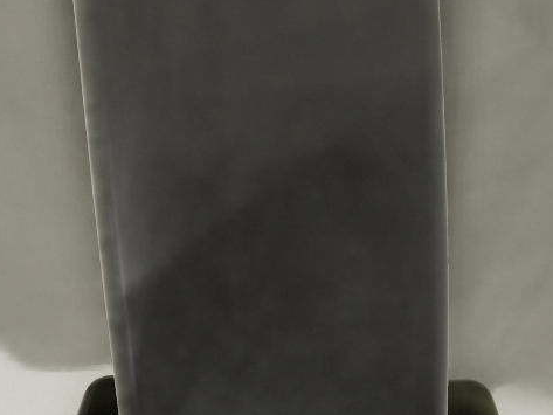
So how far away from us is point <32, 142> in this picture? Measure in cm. Roughly 8.3 centimetres
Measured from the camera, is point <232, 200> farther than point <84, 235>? No
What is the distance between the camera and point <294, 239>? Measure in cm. Roughly 6.3 centimetres
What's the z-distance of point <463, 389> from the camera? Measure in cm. Roughly 8.7 centimetres
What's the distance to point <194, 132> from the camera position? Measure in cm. Roughly 6.1 centimetres
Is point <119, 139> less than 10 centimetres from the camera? Yes
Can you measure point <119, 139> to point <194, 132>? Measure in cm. Roughly 0.4 centimetres
